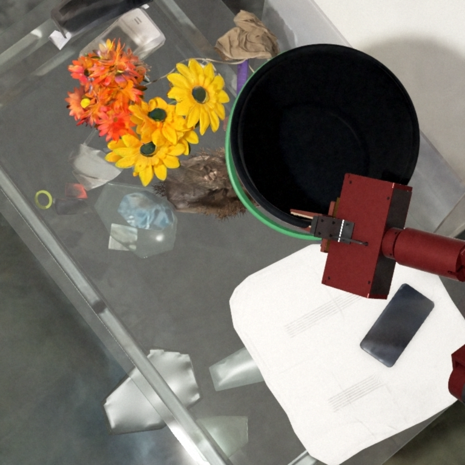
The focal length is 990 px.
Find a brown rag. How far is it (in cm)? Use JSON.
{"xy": [262, 42], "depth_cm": 191.7}
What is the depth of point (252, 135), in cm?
145.5
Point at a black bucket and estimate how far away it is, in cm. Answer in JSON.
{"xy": [324, 105], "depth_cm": 149.1}
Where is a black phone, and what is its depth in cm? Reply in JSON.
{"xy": [405, 311], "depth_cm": 179.6}
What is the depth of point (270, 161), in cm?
148.8
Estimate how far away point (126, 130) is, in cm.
168.1
